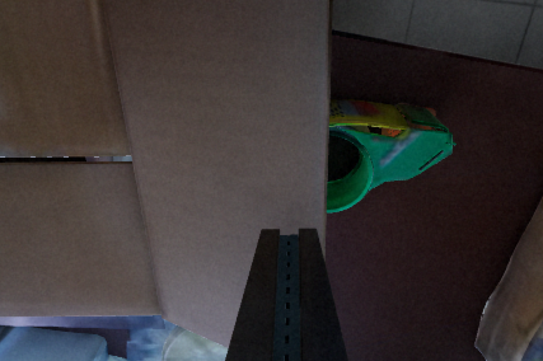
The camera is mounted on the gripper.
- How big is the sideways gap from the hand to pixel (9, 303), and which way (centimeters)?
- 13.7 centimeters left
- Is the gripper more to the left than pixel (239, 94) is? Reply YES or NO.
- NO
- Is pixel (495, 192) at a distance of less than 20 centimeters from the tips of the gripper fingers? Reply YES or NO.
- NO
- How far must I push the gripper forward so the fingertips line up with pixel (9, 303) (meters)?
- 0.068 meters
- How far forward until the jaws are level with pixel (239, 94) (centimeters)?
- 4.1 centimeters
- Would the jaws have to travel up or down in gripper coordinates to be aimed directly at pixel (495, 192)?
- down
